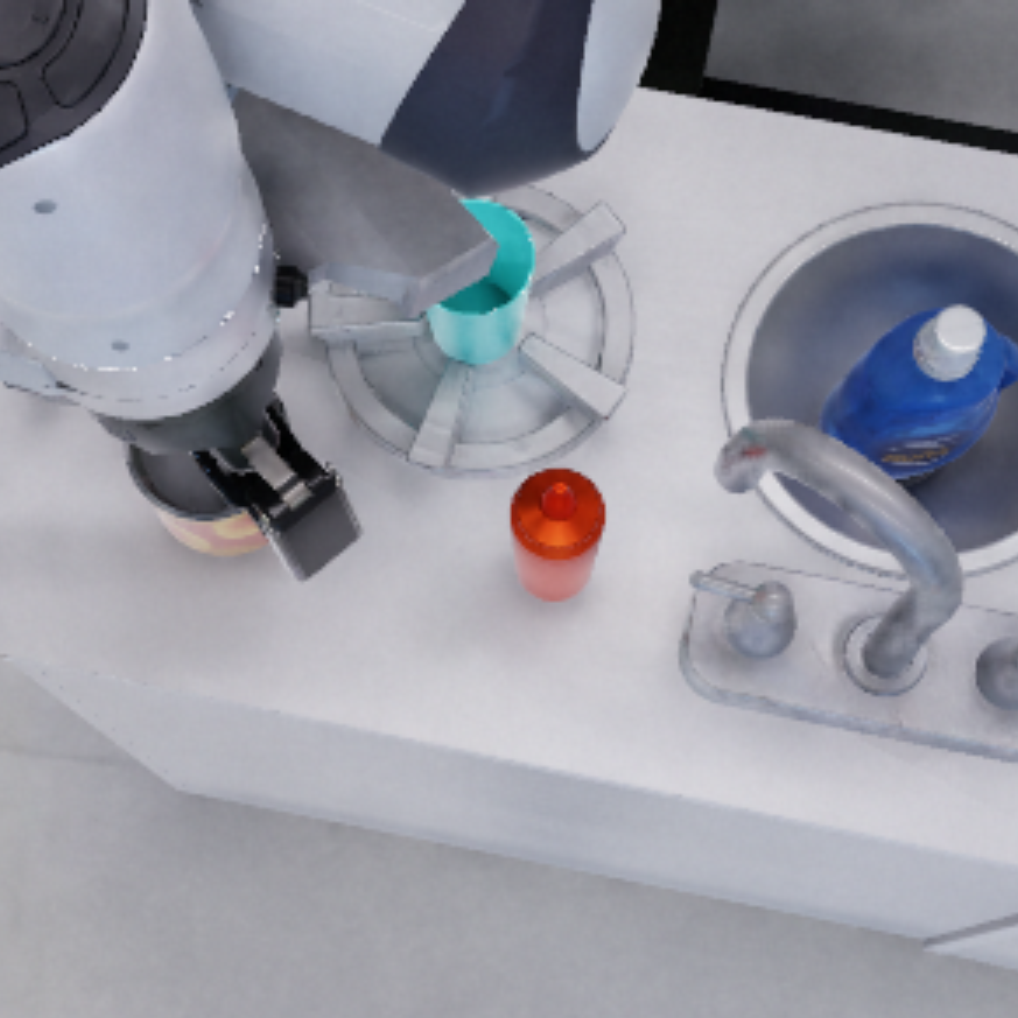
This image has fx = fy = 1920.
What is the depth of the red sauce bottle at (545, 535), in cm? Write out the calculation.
Real span ≈ 3.3 cm
Endpoints: (511, 535), (601, 535)
Span in the image = 601 - 511 = 90 px
Distance = focal length × real span / span in the image = 1920 × 3.3 / 90 = 70.4 cm
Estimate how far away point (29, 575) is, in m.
0.81
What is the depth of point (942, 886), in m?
0.93
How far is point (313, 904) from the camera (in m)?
1.22
